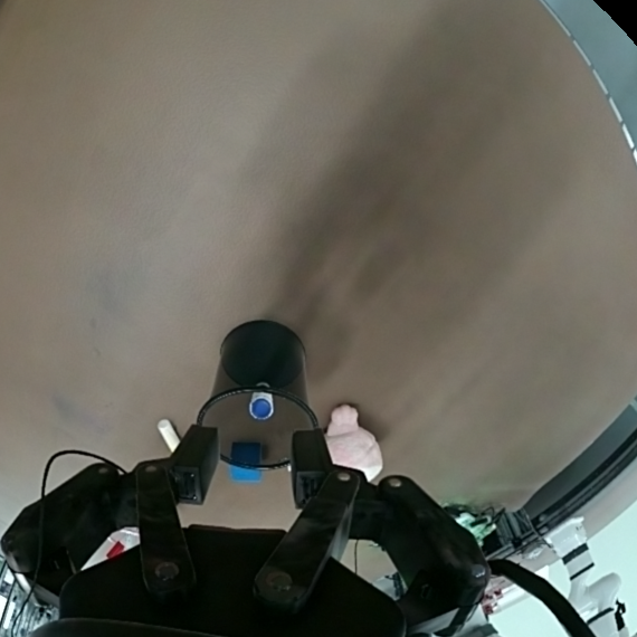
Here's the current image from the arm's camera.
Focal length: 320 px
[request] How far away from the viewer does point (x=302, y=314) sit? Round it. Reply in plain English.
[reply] Roughly 29cm from the viewpoint.
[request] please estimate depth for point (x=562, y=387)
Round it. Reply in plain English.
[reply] Looks like 38cm.
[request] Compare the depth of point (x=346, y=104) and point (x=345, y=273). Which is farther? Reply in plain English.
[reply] My answer is point (x=345, y=273).
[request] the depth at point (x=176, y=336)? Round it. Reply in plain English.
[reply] Somewhere near 28cm.
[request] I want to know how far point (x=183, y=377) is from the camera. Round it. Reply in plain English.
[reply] Depth: 30cm.
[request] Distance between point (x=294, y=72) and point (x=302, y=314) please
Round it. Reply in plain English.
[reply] About 20cm, straight-line.
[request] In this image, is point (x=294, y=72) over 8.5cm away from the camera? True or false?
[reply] true
